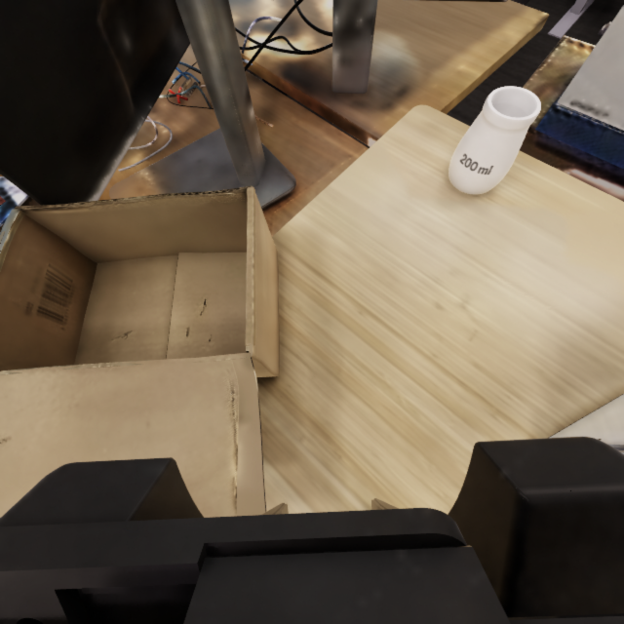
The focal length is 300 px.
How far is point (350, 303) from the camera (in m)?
0.342
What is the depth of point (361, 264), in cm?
36.0
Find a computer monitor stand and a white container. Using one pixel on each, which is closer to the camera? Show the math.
Computer monitor stand: at (358, 16), depth ~ 45.3 cm
White container: at (514, 106), depth ~ 32.7 cm
Depths: 32.7 < 45.3
Closer to the camera: white container
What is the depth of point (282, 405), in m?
0.305
